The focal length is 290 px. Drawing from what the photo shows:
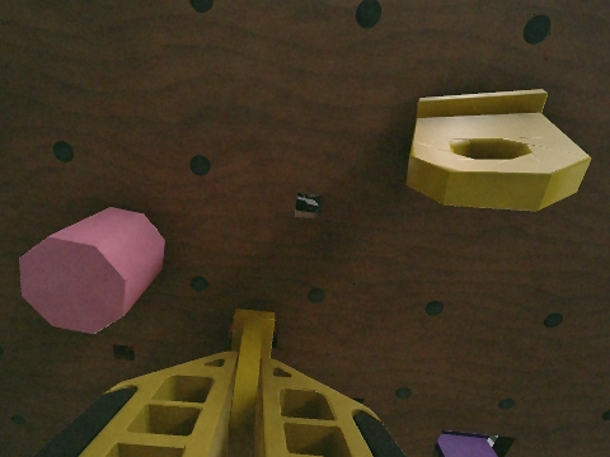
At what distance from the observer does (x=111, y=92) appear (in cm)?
7.2

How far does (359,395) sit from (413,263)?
60 mm

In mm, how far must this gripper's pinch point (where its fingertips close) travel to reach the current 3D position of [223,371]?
21

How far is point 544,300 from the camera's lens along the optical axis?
0.353 ft

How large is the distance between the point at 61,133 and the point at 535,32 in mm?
124

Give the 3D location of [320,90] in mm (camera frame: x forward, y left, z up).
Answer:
(77, -3, 36)

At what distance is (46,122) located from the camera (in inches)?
2.86

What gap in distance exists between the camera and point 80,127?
74mm

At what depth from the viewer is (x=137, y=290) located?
0.069 meters

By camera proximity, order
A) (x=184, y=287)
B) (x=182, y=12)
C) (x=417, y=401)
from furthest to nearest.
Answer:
(x=417, y=401) > (x=184, y=287) > (x=182, y=12)

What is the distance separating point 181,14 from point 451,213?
0.298ft

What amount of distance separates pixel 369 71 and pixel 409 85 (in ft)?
0.037

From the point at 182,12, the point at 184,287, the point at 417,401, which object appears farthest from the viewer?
the point at 417,401

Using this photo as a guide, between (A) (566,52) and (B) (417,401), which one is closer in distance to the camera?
(A) (566,52)

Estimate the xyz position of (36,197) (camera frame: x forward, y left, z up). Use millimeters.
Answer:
(79, 83, 10)

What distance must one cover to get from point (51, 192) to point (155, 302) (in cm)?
4.8

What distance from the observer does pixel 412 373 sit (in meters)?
0.116

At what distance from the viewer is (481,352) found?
11.4 centimetres

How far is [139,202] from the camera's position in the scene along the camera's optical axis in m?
0.083

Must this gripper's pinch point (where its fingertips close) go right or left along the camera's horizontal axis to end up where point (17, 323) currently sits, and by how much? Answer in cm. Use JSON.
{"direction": "left", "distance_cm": 8.9}

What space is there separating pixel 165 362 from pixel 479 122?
0.405 feet

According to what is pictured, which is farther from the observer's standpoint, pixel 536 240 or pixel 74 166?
pixel 536 240

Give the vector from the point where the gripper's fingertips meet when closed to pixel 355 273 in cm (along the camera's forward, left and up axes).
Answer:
(0.7, -3.4, 3.1)

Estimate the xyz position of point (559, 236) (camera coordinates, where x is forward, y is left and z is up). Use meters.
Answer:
(0.099, -0.075, -0.003)

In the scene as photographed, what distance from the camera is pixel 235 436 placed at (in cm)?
6.8

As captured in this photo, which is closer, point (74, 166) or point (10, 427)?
point (74, 166)

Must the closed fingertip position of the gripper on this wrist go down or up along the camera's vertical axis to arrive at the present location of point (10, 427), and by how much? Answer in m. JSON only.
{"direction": "down", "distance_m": 0.044}
